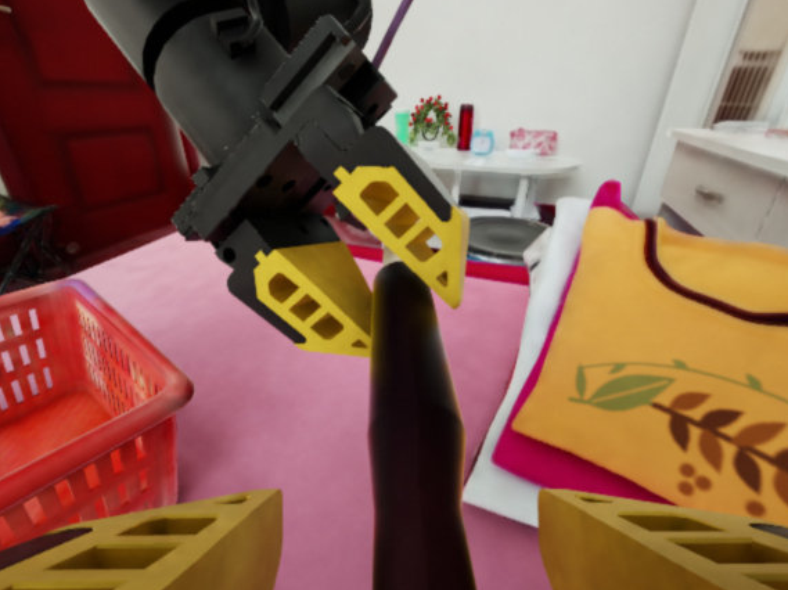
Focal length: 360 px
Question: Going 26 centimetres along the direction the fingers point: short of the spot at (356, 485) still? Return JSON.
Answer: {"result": false}

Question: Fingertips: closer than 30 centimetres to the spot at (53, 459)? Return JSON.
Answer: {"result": true}

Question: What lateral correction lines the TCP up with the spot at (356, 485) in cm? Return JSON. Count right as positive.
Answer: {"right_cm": -2.5}

